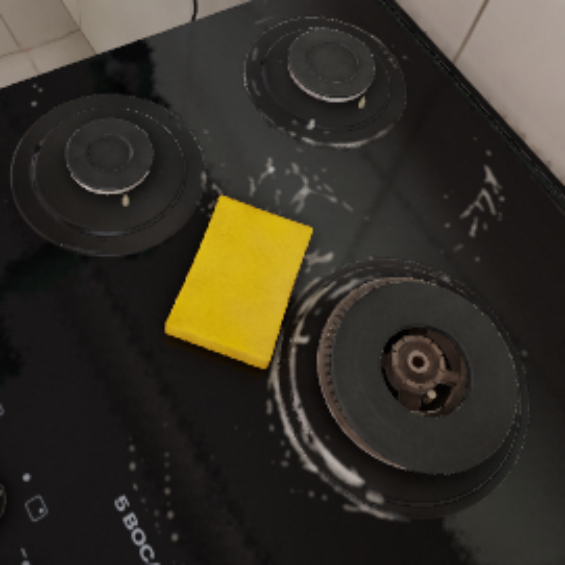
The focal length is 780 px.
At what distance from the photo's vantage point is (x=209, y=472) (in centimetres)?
56.3

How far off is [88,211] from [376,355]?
24.9 cm

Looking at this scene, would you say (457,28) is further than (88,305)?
Yes

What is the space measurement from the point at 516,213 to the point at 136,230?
33.4 cm

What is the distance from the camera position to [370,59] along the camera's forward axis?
2.321 feet

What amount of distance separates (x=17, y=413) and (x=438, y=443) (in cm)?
28.9

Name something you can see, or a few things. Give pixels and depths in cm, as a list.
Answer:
- large black burner ring (376, 407): 56.5 cm
- yellow sponge (232, 286): 59.9 cm

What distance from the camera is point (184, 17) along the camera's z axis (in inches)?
49.89

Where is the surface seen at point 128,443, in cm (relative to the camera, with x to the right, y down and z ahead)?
(-10.5, 10.5, 56.1)

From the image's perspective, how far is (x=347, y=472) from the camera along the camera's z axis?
1.874ft

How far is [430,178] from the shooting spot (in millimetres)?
696

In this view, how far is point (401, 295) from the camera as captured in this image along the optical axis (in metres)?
0.605

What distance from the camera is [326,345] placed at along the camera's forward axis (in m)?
0.585

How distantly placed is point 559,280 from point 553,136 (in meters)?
0.136

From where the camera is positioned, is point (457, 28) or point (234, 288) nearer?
point (234, 288)

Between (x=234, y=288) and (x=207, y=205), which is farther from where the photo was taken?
(x=207, y=205)

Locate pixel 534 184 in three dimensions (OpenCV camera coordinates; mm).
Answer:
(233, -93, 712)

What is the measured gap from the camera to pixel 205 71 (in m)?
0.703
